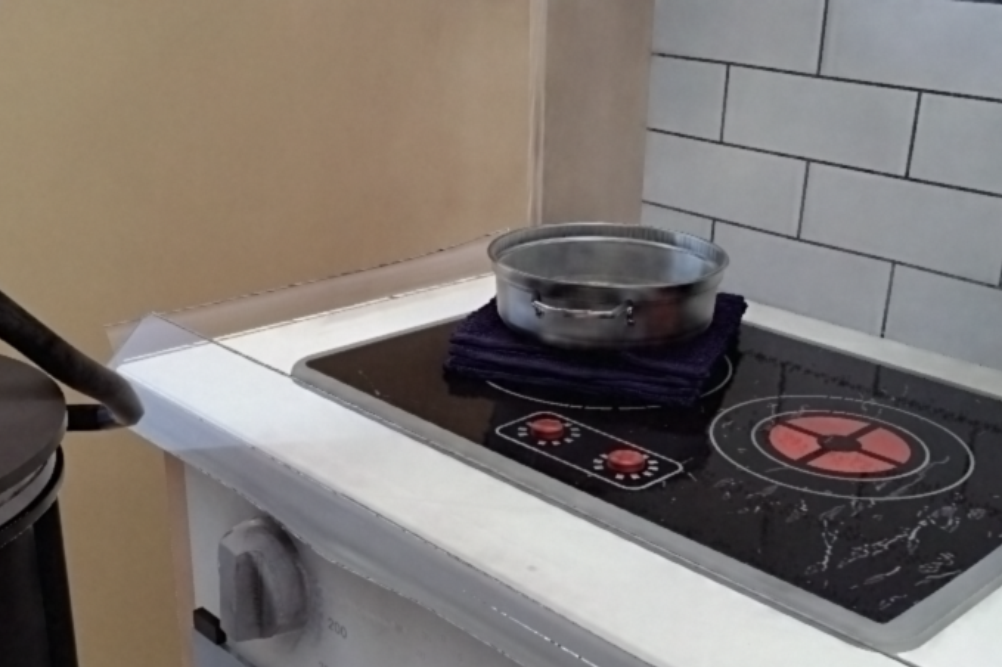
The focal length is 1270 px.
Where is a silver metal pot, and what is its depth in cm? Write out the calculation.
Location: (624, 301)
Edges: (495, 287), (716, 287)
Apparent size = 716 - 495 = 221 px
Real size ~ 8.7 cm
Distance from the camera = focal length * real size / apparent size = 1270 * 8.7 / 221 = 50.0 cm
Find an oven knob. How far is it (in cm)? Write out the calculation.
Location: (269, 568)
Edges: (260, 515), (266, 638)
Apparent size = sqrt((266 - 260)**2 + (638 - 515)**2) = 123 px
Real size ~ 4.6 cm
Distance from the camera = focal length * real size / apparent size = 1270 * 4.6 / 123 = 47.5 cm
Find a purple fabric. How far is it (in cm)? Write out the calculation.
Location: (502, 354)
Edges: (450, 354), (725, 350)
Apparent size = sqrt((725 - 450)**2 + (354 - 350)**2) = 275 px
Real size ~ 10.9 cm
Distance from the camera = focal length * real size / apparent size = 1270 * 10.9 / 275 = 50.3 cm
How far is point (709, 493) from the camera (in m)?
0.411
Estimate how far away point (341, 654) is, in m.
0.461
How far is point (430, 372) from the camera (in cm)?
50.8
